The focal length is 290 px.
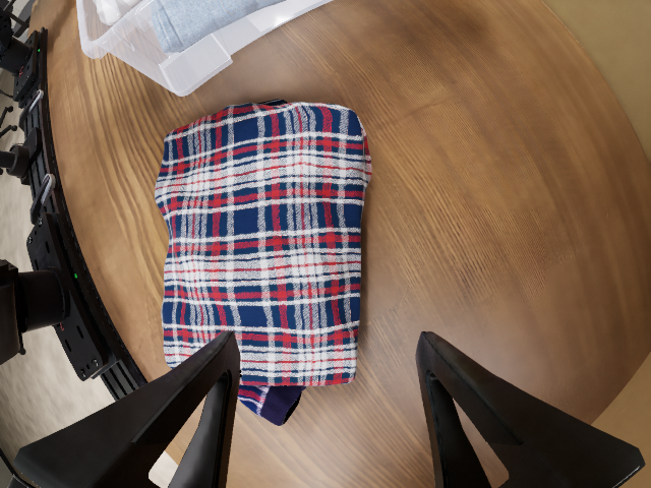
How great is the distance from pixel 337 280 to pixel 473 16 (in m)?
0.348

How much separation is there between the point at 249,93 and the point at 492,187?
10.06 inches

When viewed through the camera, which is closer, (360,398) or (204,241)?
(204,241)

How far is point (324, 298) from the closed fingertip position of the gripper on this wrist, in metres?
0.108

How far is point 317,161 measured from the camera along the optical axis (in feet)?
0.665

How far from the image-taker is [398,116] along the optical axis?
0.242m

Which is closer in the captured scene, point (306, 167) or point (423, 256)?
point (306, 167)

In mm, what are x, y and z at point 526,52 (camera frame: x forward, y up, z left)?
(230, 234, -245)

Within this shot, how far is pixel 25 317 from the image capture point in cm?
15.7

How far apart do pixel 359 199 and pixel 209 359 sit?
0.581ft

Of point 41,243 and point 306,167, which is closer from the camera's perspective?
point 306,167

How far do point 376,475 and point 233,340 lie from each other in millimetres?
287

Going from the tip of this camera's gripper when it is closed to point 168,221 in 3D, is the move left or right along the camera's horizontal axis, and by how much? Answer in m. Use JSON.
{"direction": "left", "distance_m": 0.134}

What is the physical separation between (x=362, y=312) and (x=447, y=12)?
1.156 feet

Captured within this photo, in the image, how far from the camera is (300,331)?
198 millimetres

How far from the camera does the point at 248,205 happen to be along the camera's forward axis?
0.209 meters

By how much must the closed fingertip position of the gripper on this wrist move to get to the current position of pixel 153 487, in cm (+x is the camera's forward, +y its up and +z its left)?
(-6.1, -1.2, 3.5)

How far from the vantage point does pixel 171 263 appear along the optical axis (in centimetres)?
22.0

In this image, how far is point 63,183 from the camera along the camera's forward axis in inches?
10.67

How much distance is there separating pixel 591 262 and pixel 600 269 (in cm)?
2.2

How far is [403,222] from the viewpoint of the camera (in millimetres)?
242

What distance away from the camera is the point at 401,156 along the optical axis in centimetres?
24.2

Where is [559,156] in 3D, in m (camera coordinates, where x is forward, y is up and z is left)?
(0.230, 0.097, -0.259)

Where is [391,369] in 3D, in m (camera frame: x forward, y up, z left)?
(0.243, -0.117, -0.061)

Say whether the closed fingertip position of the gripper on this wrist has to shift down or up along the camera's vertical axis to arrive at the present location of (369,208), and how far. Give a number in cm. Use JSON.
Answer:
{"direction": "up", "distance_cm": 6.7}
